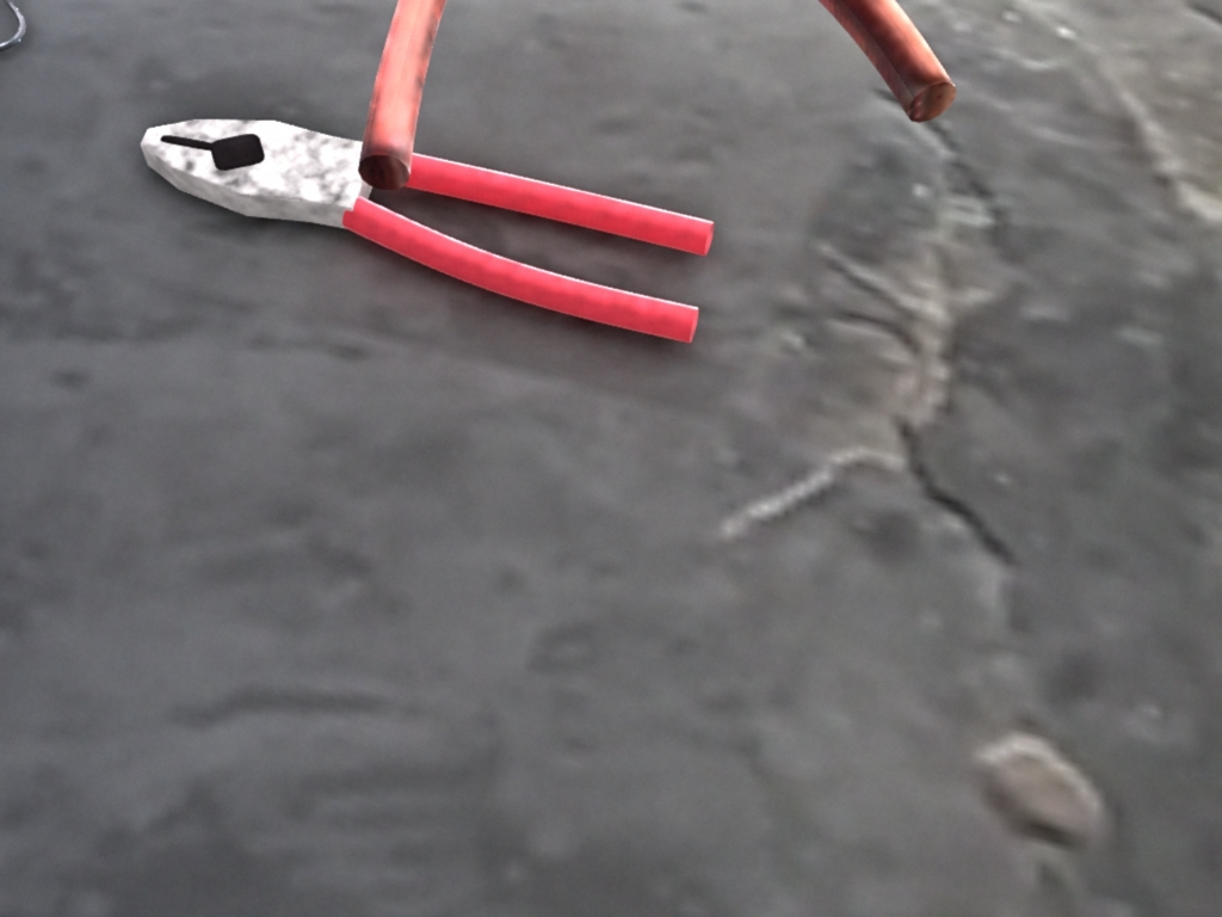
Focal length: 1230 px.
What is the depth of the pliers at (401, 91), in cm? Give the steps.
Real size ≈ 1.0 cm
Edges: (374, 86), (421, 96)
Size in the image = √((421 - 374)² + (96 - 86)²) = 48 px
Distance from the camera = focal length × real size / size in the image = 1230 × 1.0 / 48 = 25.6 cm
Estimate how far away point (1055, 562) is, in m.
0.327
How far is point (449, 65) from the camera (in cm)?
39.8
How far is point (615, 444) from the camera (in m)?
0.333
